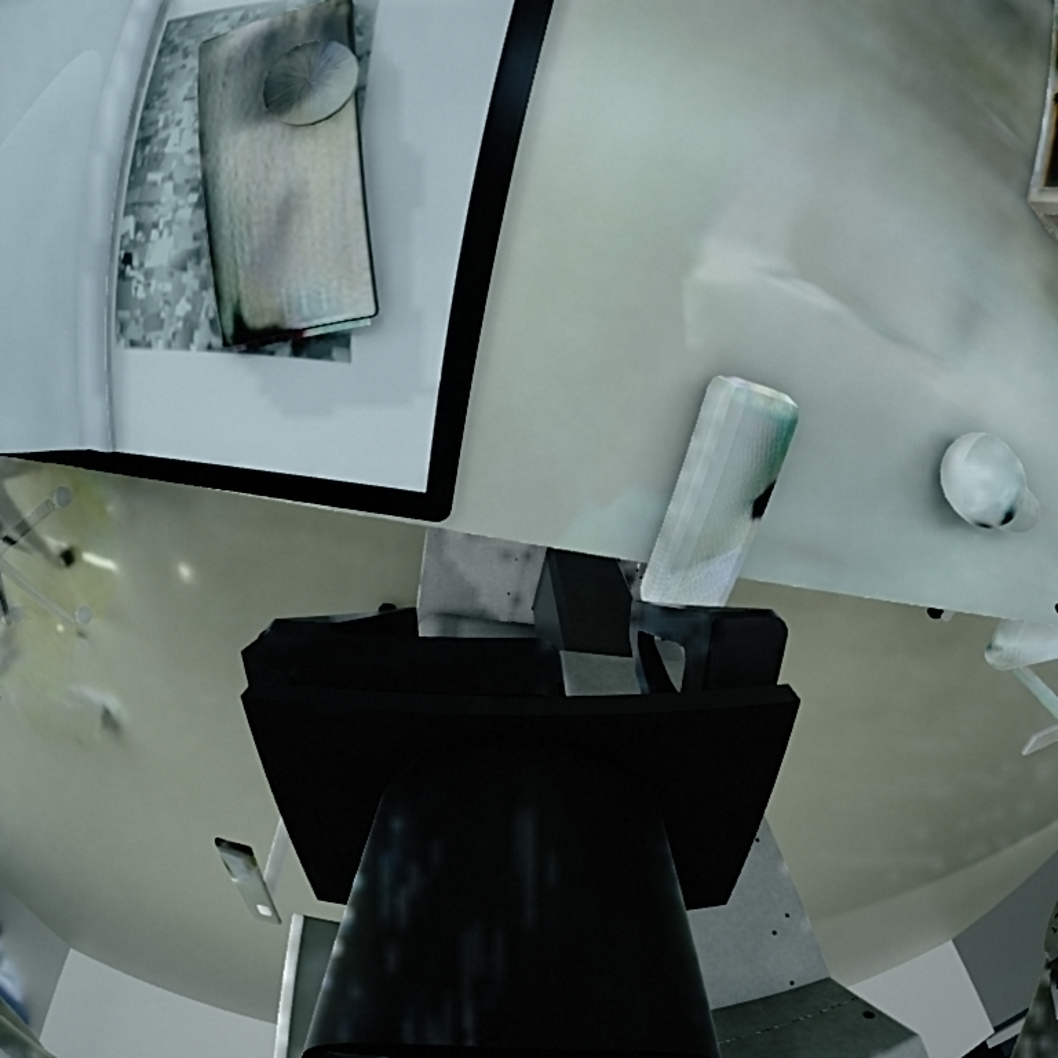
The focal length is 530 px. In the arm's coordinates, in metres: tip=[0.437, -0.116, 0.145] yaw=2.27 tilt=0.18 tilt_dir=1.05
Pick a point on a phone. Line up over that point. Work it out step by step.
Phone: pixel (254, 153)
Going straight down, the gripper lands at: (514, 521)
Gap right in the picture ≈ -0.113 m
Gap up in the picture ≈ 0.187 m
Picture right, in the arm's axes = (cos(yaw), sin(yaw)) = (cos(2.27), sin(2.27)) = (-0.644, 0.765)
Picture up, in the arm's axes = (-sin(yaw), cos(yaw)) = (-0.765, -0.644)
Move = gap right × picture right + gap up × picture up = -0.113 × (-0.644, 0.765) + 0.187 × (-0.765, -0.644) = (-0.070, -0.207) m
New position = tip + move = (0.437, -0.116) + (-0.070, -0.207) = (0.367, -0.323) m
Distance to move = √((-0.070)² + (-0.207)²) = 0.219 m
Lined up before moving (within 0.02 m)? 0.219 ≥ 0.02, so no
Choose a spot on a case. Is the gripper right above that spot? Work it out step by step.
Case: pixel (748, 413)
Going straight down, the gripper lands at: (514, 521)
Gap right in the picture ≈ 0.102 m
Gap up in the picture ≈ 0.066 m
Picture right, in the arm's axes = (cos(yaw), sin(yaw)) = (cos(2.27), sin(2.27)) = (-0.644, 0.765)
Picture up, in the arm's axes = (-sin(yaw), cos(yaw)) = (-0.765, -0.644)
Move = gap right × picture right + gap up × picture up = 0.102 × (-0.644, 0.765) + 0.066 × (-0.765, -0.644) = (-0.116, 0.036) m
New position = tip + move = (0.437, -0.116) + (-0.116, 0.036) = (0.321, -0.080) m
Distance to move = √((-0.116)² + 0.036²) = 0.121 m
Lined up (within 0.02 m)? 0.121 ≥ 0.02, so no
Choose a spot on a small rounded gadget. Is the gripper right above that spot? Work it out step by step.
Small rounded gadget: pixel (967, 473)
Going straight down, the gripper lands at: (514, 521)
Gap right in the picture ≈ 0.264 m
Gap up in the picture ≈ 0.042 m
Picture right, in the arm's axes = (cos(yaw), sin(yaw)) = (cos(2.27), sin(2.27)) = (-0.644, 0.765)
Picture up, in the arm's axes = (-sin(yaw), cos(yaw)) = (-0.765, -0.644)
Move = gap right × picture right + gap up × picture up = 0.264 × (-0.644, 0.765) + 0.042 × (-0.765, -0.644) = (-0.202, 0.175) m
New position = tip + move = (0.437, -0.116) + (-0.202, 0.175) = (0.235, 0.059) m
Distance to move = √((-0.202)² + 0.175²) = 0.267 m
Lined up (within 0.02 m)? 0.267 ≥ 0.02, so no
